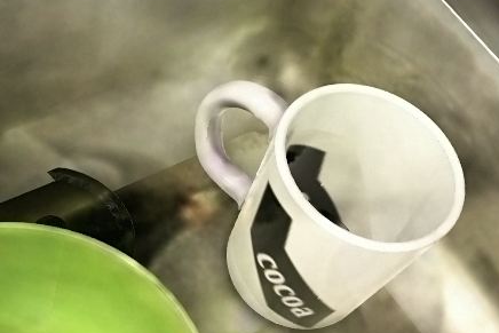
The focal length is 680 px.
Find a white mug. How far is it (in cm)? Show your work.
Position in the image: (303, 268)
Endpoints: (239, 214), (456, 155)
Size in pixels = sqrt((456 - 239)^2 + (214 - 155)^2) = 225 px
True size ≈ 10.6 cm
Depth = focal length * true size / size in pixels = 680 * 10.6 / 225 = 32.0 cm
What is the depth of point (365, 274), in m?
0.29
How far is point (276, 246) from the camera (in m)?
0.30
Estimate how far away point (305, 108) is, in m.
0.30
